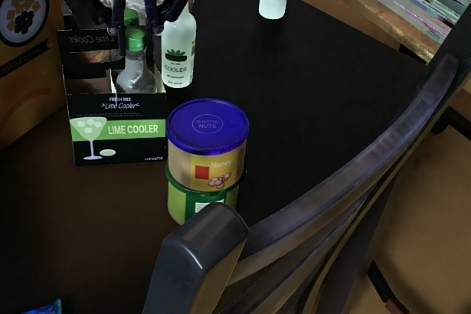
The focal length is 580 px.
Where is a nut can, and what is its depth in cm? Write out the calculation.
Position in the image: (216, 139)
Opposite edges: (207, 98), (207, 191)
Size in pixels = 191 - 98 = 93 px
Actual size: about 10.3 cm
Distance from the camera = focal length * actual size / size in pixels = 580 * 10.3 / 93 = 64.2 cm
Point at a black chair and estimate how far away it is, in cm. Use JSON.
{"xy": [192, 277], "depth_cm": 29.7}
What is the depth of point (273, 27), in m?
1.00
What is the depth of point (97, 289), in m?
0.60
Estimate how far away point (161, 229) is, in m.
0.66
